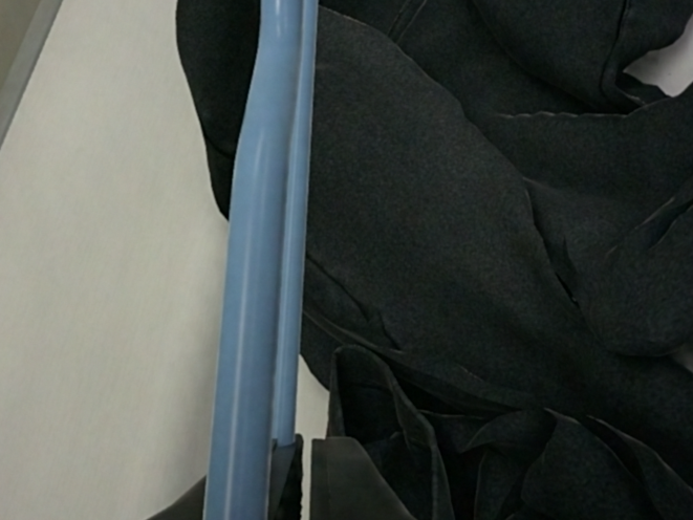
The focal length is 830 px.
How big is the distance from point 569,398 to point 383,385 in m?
0.081

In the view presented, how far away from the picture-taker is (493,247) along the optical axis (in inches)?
14.70

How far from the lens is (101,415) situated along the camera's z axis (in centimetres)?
45.7

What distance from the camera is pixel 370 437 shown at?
37.2 cm

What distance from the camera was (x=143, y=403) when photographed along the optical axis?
17.75 inches

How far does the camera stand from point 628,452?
29.1 centimetres

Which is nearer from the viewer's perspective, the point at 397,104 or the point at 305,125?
the point at 305,125

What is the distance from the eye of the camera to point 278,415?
0.332ft

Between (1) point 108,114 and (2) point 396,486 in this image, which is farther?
(1) point 108,114

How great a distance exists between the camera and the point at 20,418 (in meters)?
0.476

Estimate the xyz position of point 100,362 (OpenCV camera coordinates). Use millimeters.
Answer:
(-141, 58, 474)

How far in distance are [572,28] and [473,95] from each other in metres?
0.074

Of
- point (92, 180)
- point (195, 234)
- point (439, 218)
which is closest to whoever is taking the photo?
point (439, 218)

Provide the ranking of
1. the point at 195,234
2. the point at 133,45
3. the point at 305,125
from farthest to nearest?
the point at 133,45 > the point at 195,234 > the point at 305,125

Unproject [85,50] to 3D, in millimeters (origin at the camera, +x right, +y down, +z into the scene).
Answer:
(-198, -159, 619)

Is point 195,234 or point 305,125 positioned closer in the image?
point 305,125

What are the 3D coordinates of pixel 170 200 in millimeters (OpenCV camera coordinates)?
(-110, -37, 514)

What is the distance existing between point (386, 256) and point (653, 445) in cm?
14.1

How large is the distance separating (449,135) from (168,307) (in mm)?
190

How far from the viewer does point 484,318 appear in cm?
38.1

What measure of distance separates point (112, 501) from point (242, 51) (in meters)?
0.250

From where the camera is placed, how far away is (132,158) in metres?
0.544

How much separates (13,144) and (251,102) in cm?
58.7
